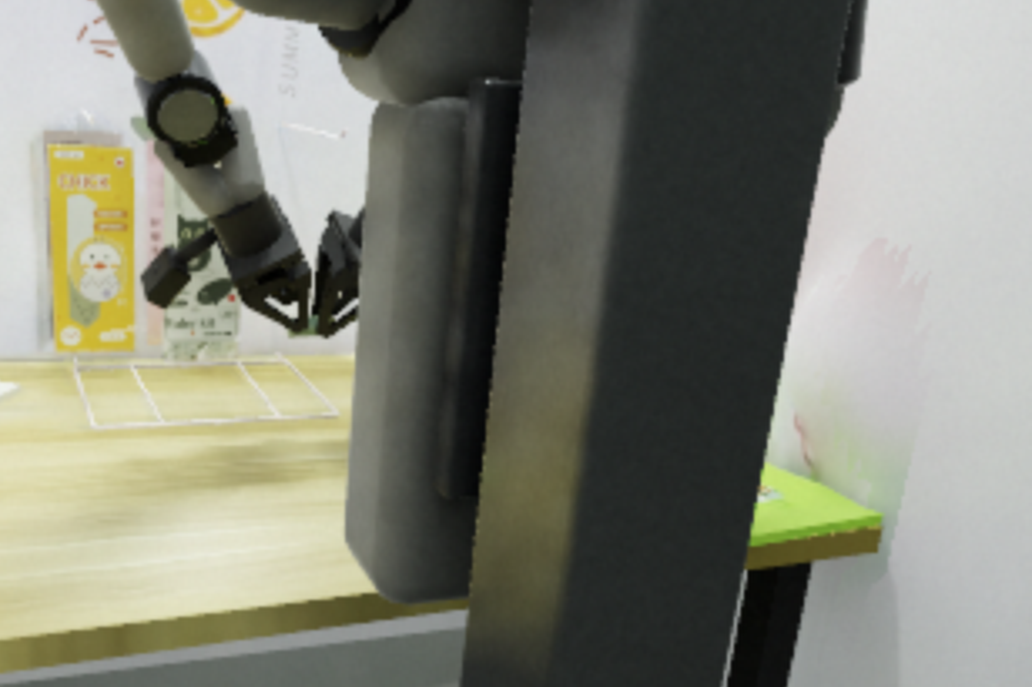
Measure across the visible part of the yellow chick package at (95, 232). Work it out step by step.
True size ≈ 8.2 cm
Endpoints: (51, 232), (137, 232)
Size in pixels = 137 - 51 = 86 px
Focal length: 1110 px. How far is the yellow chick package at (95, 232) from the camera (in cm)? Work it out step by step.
Depth = focal length × true size / size in pixels = 1110 × 8.2 / 86 = 105.8 cm
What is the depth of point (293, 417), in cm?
116.4
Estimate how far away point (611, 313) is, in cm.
46.0
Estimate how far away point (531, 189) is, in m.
0.511
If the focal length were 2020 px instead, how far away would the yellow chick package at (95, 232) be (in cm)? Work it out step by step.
Depth = focal length × true size / size in pixels = 2020 × 8.2 / 86 = 192.6 cm
